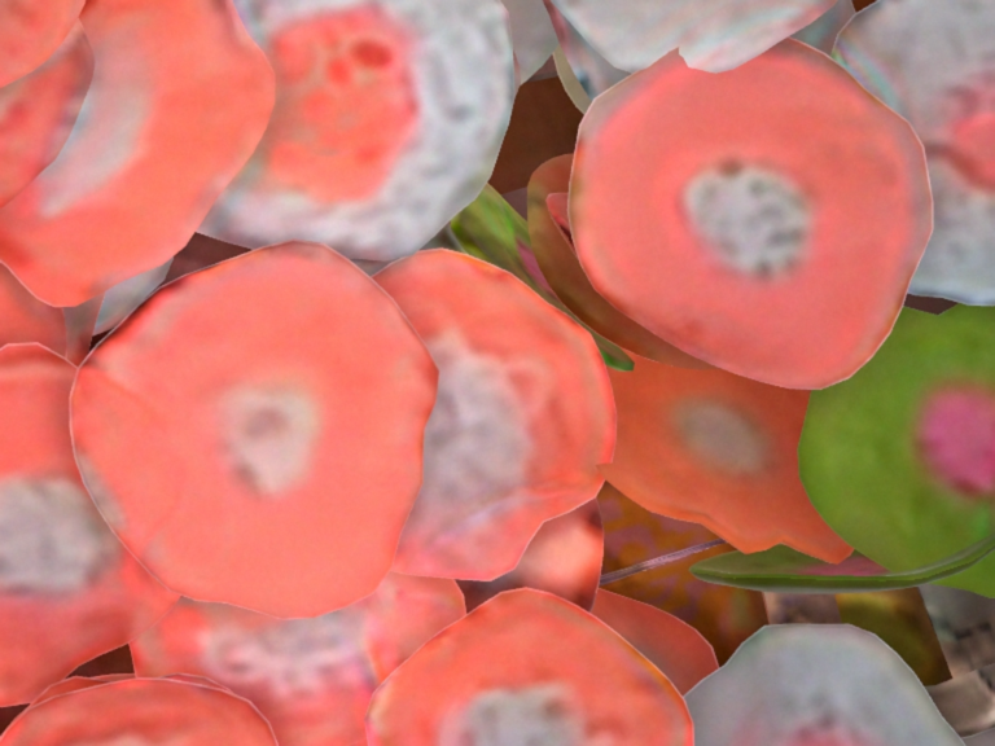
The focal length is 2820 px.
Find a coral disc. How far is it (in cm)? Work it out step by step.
Position in the image: (740, 166)
Endpoints: (583, 116), (910, 280)
Size in the image = √((910 − 583)² + (280 − 116)²) = 366 px
Real size ≈ 7.1 cm
Depth = focal length × real size / size in the image = 2820 × 7.1 / 366 = 54.7 cm
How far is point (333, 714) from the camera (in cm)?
54.6
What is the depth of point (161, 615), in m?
0.546
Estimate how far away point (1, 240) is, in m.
0.576
